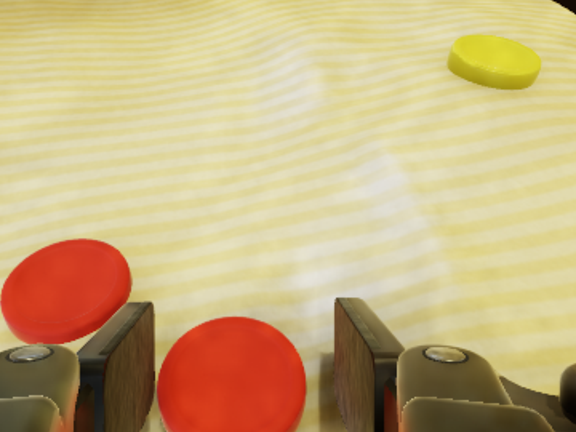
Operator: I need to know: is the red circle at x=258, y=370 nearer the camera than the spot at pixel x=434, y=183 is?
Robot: Yes.
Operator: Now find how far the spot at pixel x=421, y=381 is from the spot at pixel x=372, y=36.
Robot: 18.9 centimetres.
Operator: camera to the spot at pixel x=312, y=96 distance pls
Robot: 19.0 centimetres.
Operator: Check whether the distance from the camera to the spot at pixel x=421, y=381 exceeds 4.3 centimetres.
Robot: Yes.
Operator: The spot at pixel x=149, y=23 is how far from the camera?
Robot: 23.9 centimetres.
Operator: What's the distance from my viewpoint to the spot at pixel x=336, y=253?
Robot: 13.9 centimetres.
